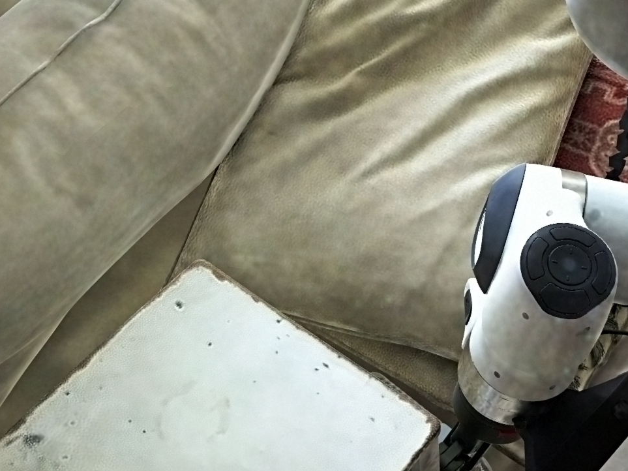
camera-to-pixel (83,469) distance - 87.1 cm
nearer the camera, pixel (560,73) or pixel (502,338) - pixel (502,338)
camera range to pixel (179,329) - 94.3 cm
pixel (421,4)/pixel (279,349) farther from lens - pixel (421,4)
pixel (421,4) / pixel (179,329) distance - 46.4 cm
